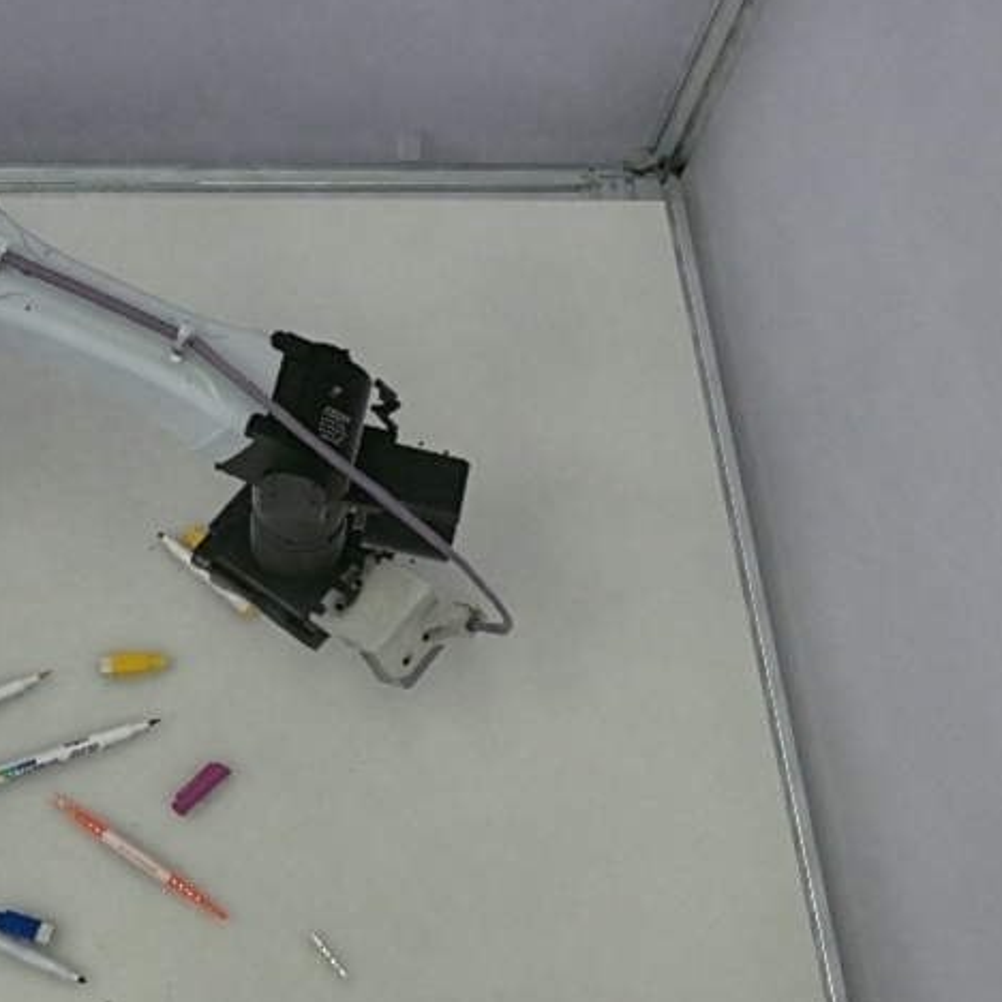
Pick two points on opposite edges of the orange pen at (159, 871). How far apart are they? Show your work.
True span ≈ 13.6 cm
Opposite edges: (51, 796), (226, 918)
Apparent span = √((226 − 51)² + (918 − 796)²) = 213 px
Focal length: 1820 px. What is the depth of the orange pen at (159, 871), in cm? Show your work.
Distance = focal length × true span / apparent span = 1820 × 13.6 / 213 = 116.2 cm
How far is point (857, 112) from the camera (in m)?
1.234
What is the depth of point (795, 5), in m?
1.331
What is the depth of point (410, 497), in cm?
102.6
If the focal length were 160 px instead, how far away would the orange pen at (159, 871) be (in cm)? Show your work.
Distance = focal length × true span / apparent span = 160 × 13.6 / 213 = 10.2 cm
